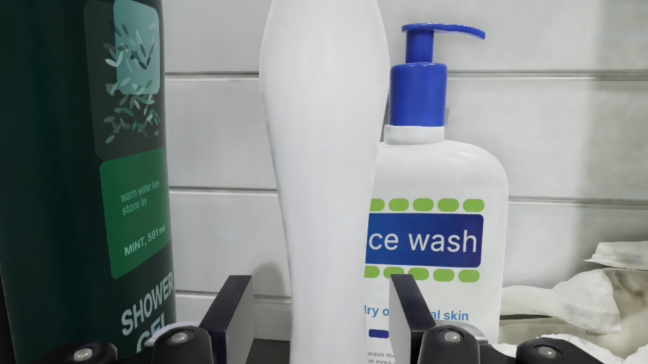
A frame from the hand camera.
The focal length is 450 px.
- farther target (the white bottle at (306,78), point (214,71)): point (214,71)
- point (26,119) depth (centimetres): 14
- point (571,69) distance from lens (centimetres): 25
